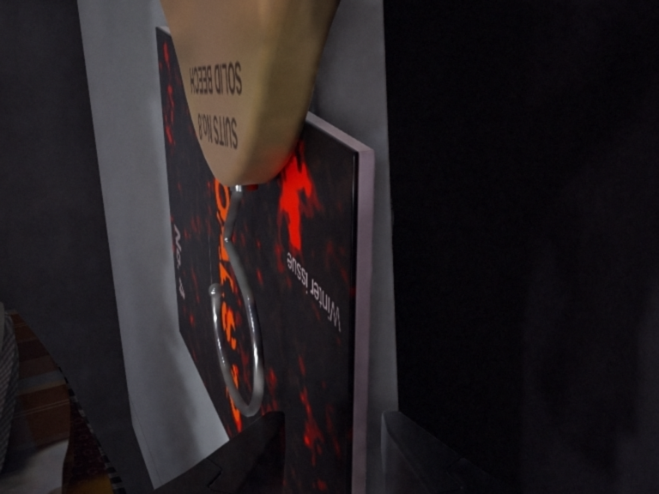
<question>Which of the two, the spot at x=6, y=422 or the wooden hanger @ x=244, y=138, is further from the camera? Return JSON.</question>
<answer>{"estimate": "spot at x=6, y=422"}</answer>
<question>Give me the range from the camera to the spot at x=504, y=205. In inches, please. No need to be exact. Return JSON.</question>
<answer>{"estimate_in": 12}</answer>
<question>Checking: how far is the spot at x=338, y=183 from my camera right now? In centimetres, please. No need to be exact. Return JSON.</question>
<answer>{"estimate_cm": 15}</answer>
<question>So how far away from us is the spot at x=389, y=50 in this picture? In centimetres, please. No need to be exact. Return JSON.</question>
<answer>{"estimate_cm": 37}</answer>
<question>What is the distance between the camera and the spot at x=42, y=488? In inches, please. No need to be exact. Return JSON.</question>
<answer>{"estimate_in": 14}</answer>
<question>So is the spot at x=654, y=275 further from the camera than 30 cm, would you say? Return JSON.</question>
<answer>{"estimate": false}</answer>
